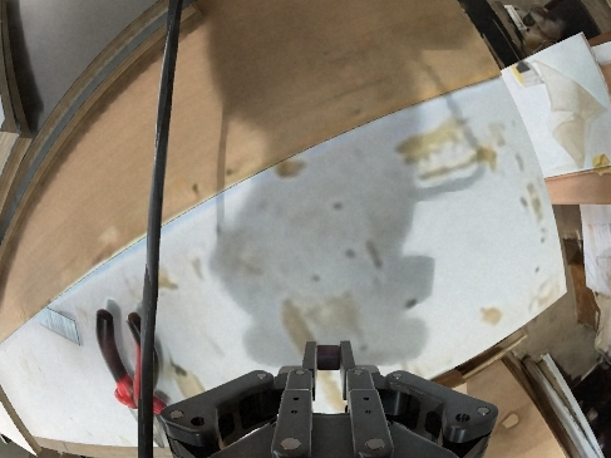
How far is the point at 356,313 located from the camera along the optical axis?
0.608 ft

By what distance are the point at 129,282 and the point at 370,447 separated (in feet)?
0.696

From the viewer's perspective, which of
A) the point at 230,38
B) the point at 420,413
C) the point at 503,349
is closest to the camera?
the point at 420,413

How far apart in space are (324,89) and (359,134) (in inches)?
1.56

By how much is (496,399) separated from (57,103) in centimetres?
131.2

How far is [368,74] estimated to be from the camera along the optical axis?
16.8cm

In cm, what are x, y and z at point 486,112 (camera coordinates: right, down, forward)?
(13.3, -8.7, 16.3)

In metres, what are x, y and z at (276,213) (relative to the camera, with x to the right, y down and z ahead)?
(-0.019, -0.010, 0.182)

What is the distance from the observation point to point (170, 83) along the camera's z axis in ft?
0.311

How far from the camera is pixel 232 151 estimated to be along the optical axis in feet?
0.589

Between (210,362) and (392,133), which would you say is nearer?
(392,133)

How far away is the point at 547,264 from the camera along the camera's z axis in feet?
0.560

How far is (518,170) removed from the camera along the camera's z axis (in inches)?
6.51

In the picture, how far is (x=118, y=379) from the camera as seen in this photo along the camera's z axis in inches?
7.44

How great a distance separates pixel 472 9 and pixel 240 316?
137.1cm

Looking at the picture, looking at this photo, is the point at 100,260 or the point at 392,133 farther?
the point at 100,260

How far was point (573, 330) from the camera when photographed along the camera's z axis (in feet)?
3.091
